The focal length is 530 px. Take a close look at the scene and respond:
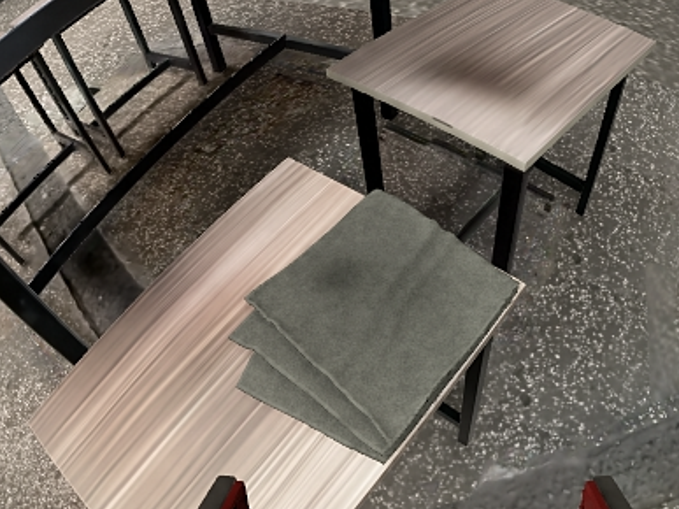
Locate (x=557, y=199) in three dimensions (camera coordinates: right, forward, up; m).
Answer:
(0.462, 1.064, 0.127)

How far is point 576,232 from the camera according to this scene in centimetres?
100.6

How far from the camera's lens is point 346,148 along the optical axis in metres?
1.25

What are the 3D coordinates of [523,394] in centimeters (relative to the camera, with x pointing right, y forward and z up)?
(30.9, 82.9, -23.3)

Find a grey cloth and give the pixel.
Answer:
[397,311]

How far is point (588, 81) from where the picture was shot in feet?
2.07

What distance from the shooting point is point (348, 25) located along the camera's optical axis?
1.61 meters

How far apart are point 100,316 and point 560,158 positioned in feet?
3.57

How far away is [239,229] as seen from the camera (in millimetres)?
552

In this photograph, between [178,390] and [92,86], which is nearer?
[178,390]

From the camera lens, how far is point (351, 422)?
1.322 feet

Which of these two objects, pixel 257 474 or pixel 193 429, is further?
pixel 193 429

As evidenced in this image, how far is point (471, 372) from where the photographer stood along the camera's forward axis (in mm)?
569

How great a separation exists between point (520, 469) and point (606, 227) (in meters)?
0.55

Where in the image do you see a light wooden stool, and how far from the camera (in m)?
(132, 388), 0.459 m

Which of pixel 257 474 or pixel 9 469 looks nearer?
pixel 257 474

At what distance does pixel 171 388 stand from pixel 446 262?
27.6 cm

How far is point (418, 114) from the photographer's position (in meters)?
0.64

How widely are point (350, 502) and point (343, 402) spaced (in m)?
0.08
